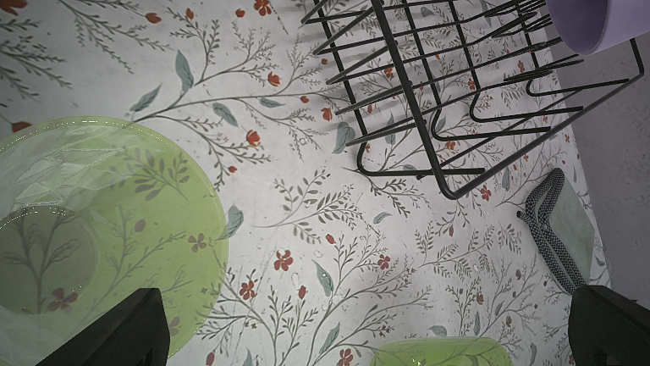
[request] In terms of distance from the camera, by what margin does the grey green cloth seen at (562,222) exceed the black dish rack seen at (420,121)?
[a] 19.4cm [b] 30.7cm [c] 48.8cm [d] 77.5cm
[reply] b
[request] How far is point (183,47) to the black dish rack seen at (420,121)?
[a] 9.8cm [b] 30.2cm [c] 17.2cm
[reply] c
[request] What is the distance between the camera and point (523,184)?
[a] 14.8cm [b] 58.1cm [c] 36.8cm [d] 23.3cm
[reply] b
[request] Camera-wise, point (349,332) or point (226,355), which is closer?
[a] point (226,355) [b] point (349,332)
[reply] a
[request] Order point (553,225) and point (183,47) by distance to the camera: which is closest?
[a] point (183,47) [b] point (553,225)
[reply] a
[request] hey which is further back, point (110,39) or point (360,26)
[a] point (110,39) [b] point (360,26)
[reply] b
